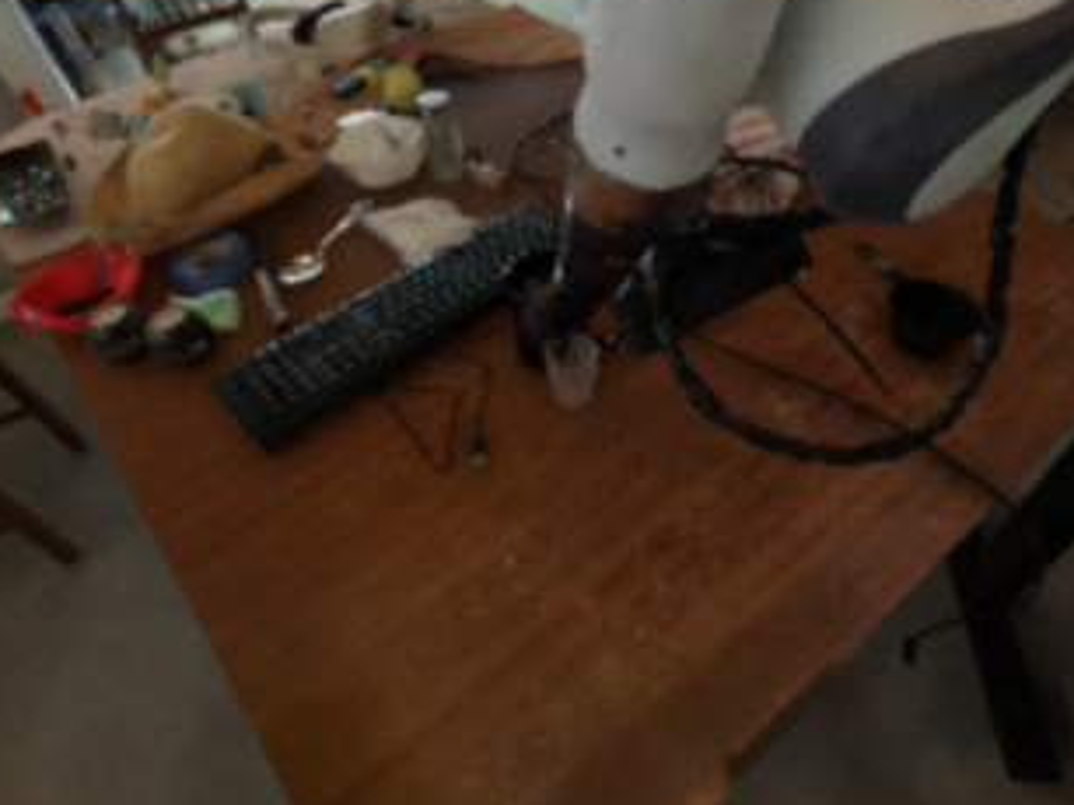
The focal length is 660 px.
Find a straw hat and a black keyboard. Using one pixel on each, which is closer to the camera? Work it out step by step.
Straw hat: at (141, 194), depth ~ 82.4 cm
Black keyboard: at (362, 358), depth ~ 68.9 cm
Compare the depths: 68.9 < 82.4
Answer: black keyboard
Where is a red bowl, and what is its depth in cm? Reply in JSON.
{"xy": [71, 288], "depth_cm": 83.0}
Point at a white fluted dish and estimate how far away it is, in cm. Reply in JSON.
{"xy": [383, 148], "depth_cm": 98.6}
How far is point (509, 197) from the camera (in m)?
0.904
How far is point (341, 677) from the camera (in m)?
0.507
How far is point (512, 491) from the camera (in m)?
0.601
